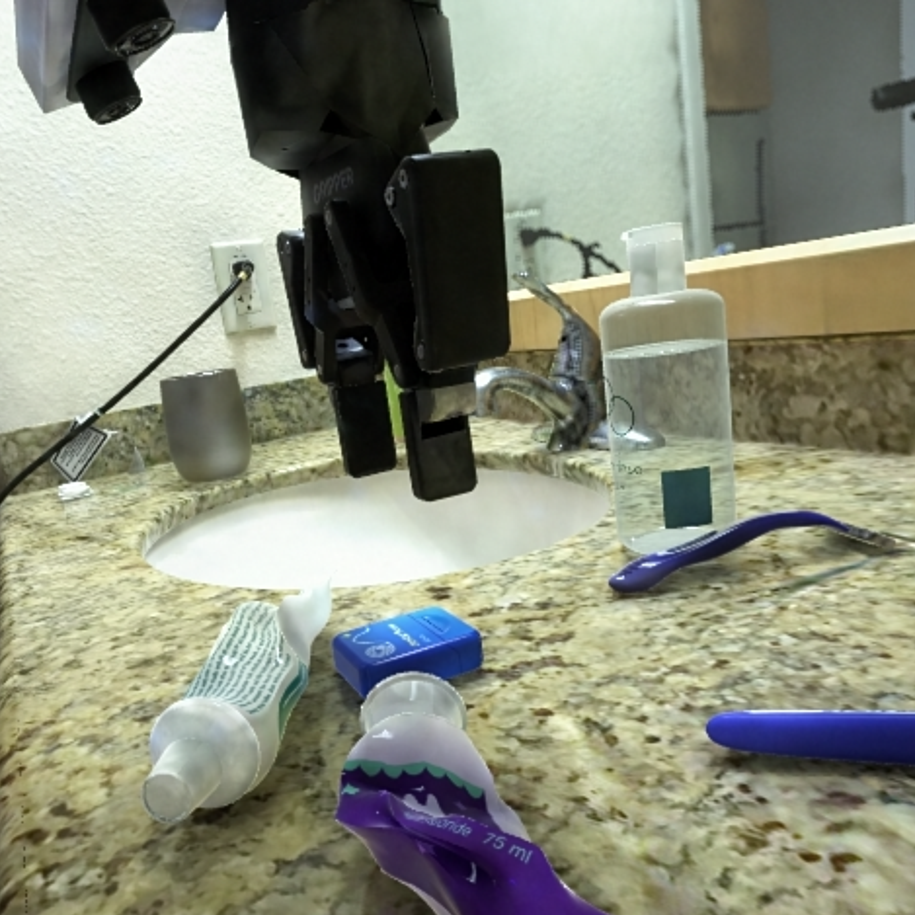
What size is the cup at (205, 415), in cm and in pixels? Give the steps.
Actual size ≈ 11.1 cm
Endpoints: (198, 372), (216, 481)
Size in the image = √((216 - 198)² + (481 - 372)²) = 110 px
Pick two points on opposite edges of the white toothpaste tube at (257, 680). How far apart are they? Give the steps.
Actual size ≈ 3.4 cm
Endpoints: (212, 649), (294, 707)
Size in the image = √((294 - 212)² + (707 - 649)²) = 100 px
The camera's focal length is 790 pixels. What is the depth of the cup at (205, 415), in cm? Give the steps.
Depth = focal length · actual size / size in the image = 790 · 11.1 / 110 = 79.7 cm
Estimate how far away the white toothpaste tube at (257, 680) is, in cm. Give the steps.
Depth = focal length · actual size / size in the image = 790 · 3.4 / 100 = 26.9 cm
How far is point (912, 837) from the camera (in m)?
0.186
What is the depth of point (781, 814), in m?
0.200
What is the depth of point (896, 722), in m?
0.209
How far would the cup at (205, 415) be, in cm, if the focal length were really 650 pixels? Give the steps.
Depth = focal length · actual size / size in the image = 650 · 11.1 / 110 = 65.6 cm
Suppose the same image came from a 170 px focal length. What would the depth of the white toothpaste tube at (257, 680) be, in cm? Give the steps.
Depth = focal length · actual size / size in the image = 170 · 3.4 / 100 = 5.8 cm
